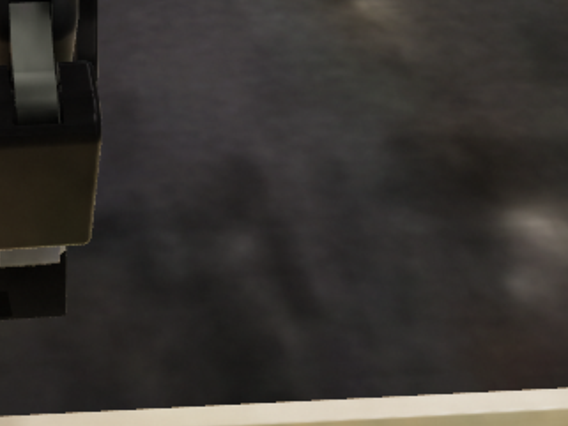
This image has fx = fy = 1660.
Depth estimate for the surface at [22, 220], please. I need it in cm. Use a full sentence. From the viewpoint of this photo, the surface at [22, 220] is 38.5 centimetres away.
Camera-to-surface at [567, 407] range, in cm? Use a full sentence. Measured from the camera, the surface at [567, 407] is 69.3 centimetres away.
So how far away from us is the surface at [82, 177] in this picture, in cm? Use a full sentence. From the lens, the surface at [82, 177] is about 37.1 centimetres away.
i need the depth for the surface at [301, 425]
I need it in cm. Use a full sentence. The surface at [301, 425] is at a depth of 67.0 centimetres.
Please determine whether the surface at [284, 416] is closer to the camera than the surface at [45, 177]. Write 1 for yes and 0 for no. 0
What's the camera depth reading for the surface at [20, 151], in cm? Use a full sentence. The surface at [20, 151] lies at roughly 35.6 centimetres from the camera.
